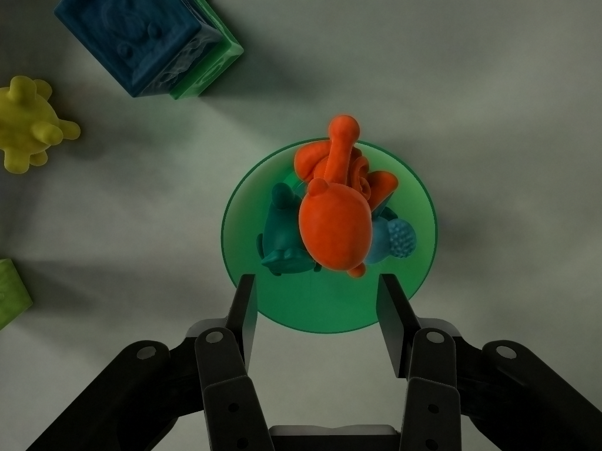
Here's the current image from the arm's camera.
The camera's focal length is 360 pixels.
Q: How far would I have to move to get from the yellow toy @ <29, 98> to the point at <136, 439> in a straight line? Report lengths in cm.
A: 26.1 cm.
Q: Tell me which of the orange toy @ <340, 197> and the yellow toy @ <29, 98> sits nearer to the lens.
A: The orange toy.
Q: Find the real distance, not the image one, between the orange toy @ <340, 197> and the point at <321, 221>. Report lengths in cm.
A: 1.6 cm.
Q: what depth is the point at <159, 271> at
Report lengths in cm.
A: 35.7 cm.
Q: Guess how far the point at <292, 263> is from the lens. Report lengths in cm.
A: 27.0 cm.
Q: what depth is the point at <321, 221> at
Report lengths in cm.
A: 17.7 cm.
Q: Does the point at <10, 339> lie beyond 30 cm of the camera? Yes or no?
A: Yes.
